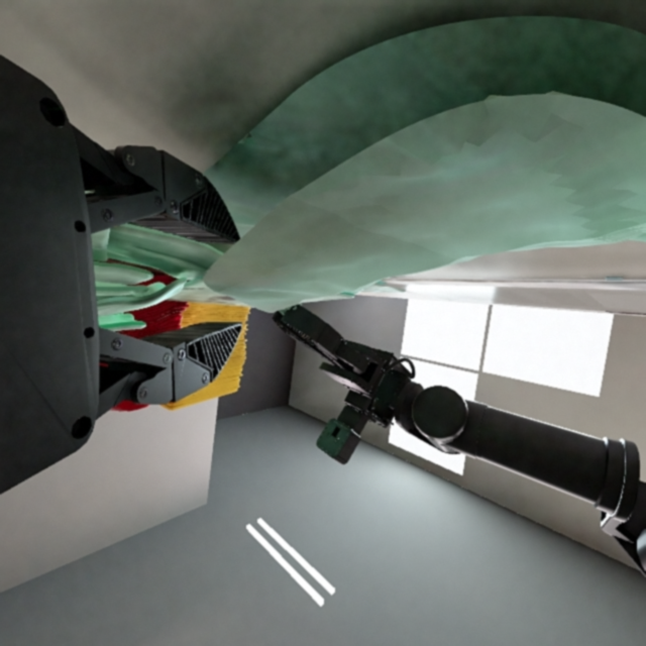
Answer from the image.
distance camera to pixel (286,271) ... 6.5 in
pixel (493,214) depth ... 3.7 in
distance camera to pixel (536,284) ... 14.8 in
